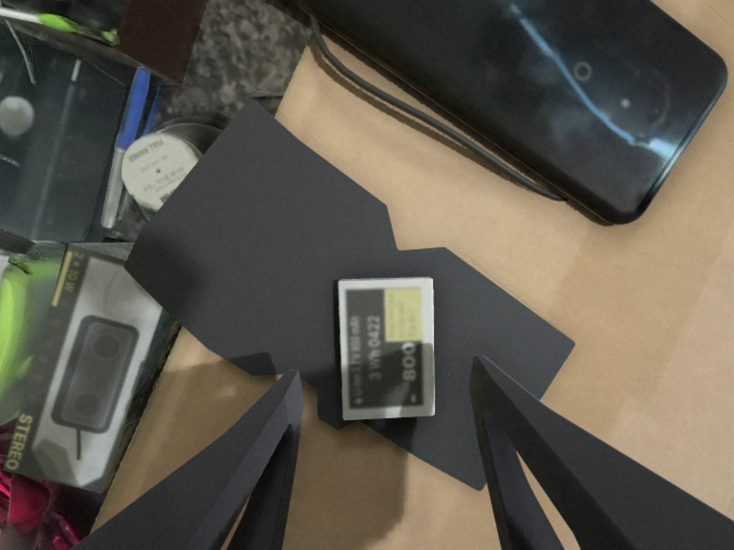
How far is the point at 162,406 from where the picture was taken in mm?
147

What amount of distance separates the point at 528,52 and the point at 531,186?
45 millimetres

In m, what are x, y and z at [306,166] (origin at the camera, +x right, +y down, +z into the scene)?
(-0.020, -0.038, 0.135)

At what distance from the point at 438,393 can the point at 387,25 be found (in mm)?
130

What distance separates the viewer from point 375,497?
14.6 centimetres

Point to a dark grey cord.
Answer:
[331, 59]

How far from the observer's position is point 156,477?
0.15 m

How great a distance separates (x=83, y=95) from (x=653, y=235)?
485 millimetres

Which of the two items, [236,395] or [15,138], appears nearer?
[236,395]

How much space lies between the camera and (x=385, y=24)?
0.406ft

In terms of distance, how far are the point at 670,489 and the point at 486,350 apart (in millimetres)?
86

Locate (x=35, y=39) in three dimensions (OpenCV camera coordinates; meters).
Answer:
(-0.292, -0.212, 0.376)

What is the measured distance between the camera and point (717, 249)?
13.2 centimetres

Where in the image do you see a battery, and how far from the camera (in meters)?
(384, 383), 0.134 meters

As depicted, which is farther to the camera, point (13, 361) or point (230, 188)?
point (13, 361)

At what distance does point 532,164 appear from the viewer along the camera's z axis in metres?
0.13

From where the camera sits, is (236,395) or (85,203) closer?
(236,395)

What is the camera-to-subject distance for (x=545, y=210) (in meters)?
0.13

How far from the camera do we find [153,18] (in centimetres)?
36.8
